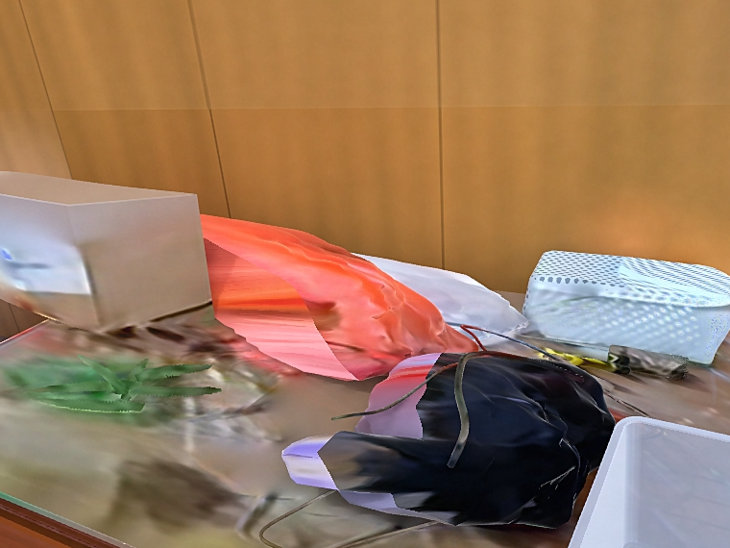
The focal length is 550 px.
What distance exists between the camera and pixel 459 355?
2.560 ft

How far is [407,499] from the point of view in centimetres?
58.7

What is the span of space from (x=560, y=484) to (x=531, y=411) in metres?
0.084

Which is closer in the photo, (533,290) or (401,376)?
(401,376)

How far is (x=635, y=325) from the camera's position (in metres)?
0.874

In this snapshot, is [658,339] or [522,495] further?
[658,339]

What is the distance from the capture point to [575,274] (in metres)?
0.933

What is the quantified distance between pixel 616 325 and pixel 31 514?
0.891 m

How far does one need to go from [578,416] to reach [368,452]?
0.261 m

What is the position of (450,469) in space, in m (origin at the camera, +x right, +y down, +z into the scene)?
(0.092, 0.209, 0.583)

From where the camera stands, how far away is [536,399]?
0.672 metres

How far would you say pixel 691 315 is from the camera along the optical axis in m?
0.828

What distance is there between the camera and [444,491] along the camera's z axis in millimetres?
575

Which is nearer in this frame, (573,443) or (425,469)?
(425,469)

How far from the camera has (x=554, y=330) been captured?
37.23 inches

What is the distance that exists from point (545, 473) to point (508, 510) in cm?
5.5

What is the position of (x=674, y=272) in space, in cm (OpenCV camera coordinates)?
(52.7, -0.2, 92.1)

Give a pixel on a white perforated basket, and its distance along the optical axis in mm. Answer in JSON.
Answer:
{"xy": [693, 295], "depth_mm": 828}
